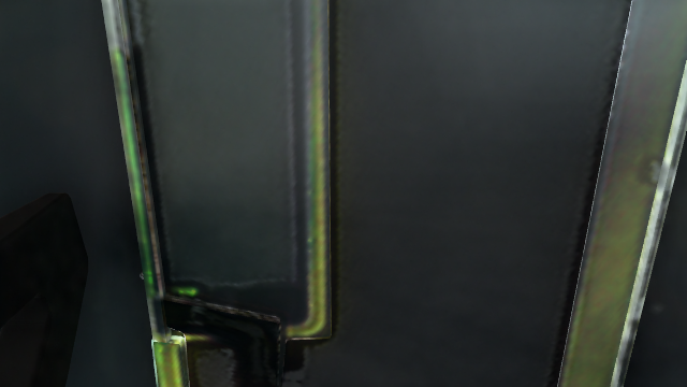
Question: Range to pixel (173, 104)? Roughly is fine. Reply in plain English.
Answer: The camera sees pixel (173, 104) at a depth of 10 centimeters.

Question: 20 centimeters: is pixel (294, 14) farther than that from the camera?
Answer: no

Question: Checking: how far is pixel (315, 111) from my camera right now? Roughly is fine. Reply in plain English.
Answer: The estimated depth of pixel (315, 111) from the camera is 10 centimeters.

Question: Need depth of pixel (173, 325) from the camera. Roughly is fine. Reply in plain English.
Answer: Pixel (173, 325) is at a depth of 11 centimeters.

